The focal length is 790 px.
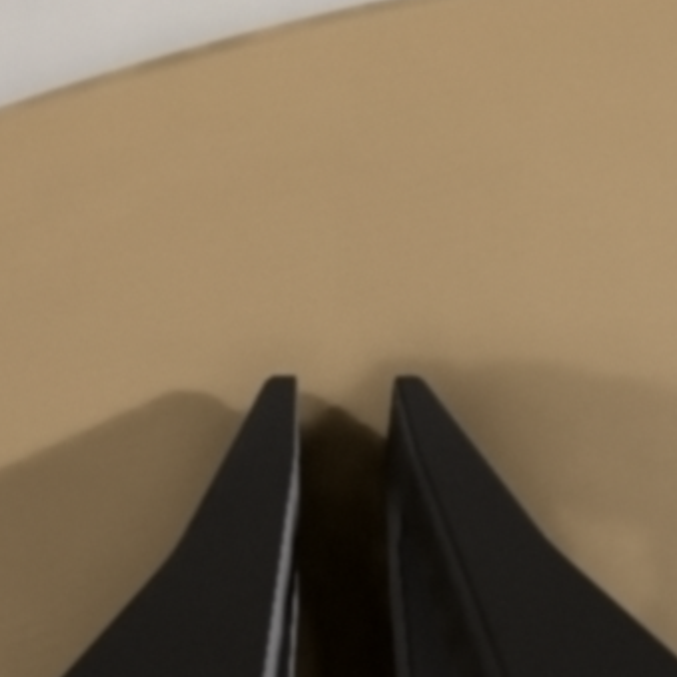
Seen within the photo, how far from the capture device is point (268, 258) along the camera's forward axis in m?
0.100

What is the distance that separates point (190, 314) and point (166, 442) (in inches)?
0.64

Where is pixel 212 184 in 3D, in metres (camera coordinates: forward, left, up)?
(0.103, 0.017, 0.020)

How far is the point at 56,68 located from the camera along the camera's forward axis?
11.1 centimetres

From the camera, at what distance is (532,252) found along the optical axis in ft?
0.335

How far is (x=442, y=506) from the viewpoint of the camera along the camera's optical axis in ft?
0.196

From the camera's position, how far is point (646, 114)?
10.9 centimetres

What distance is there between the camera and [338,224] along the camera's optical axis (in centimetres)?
10.2

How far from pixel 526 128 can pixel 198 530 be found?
7.7 centimetres

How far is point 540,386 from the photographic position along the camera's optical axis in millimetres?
97

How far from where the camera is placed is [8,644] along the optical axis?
8.5 cm

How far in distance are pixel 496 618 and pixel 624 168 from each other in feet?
0.259

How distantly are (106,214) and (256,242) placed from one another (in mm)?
21

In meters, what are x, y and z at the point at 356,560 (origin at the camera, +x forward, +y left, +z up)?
(0.091, -0.002, -0.026)

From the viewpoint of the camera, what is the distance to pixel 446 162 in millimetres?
105

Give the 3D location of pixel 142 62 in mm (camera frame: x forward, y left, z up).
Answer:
(108, 28, 40)
